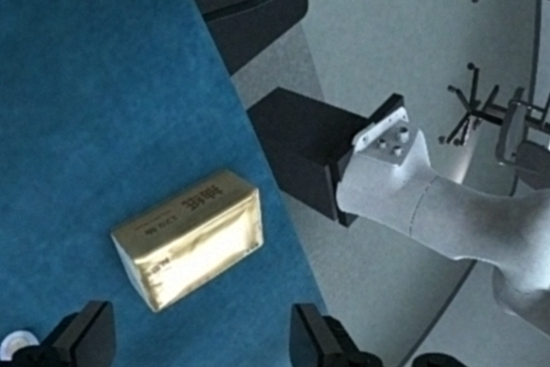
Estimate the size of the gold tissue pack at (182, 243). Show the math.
True span ≈ 16.7 cm
Opposite edges: (127, 273), (259, 202)
Span in the image = √((259 - 127)² + (273 - 202)²) = 150 px
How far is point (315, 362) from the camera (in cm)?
9.0
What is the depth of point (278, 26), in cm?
110.0
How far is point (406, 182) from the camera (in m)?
0.571
